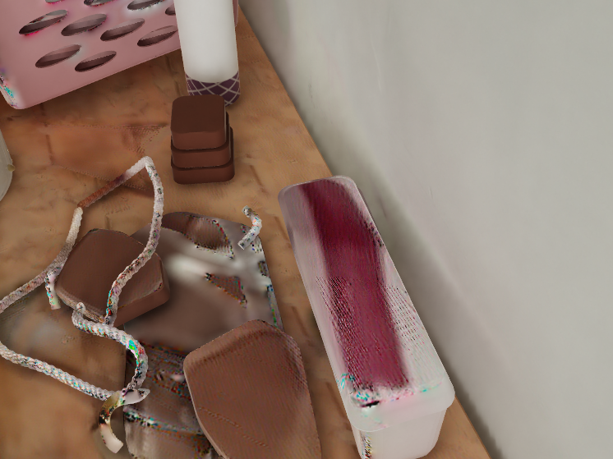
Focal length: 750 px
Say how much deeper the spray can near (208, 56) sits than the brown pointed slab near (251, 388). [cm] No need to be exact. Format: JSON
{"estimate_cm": 17}
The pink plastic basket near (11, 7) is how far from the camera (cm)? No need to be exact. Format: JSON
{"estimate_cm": 56}
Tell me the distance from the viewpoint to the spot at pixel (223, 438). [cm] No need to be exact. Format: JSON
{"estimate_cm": 41}
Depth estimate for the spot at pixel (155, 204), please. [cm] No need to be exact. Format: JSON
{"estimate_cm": 49}
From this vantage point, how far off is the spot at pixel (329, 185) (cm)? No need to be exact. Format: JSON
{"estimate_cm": 48}
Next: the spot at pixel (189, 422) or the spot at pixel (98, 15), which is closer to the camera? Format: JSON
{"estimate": "spot at pixel (189, 422)"}
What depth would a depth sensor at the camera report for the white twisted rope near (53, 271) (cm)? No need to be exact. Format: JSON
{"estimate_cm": 49}
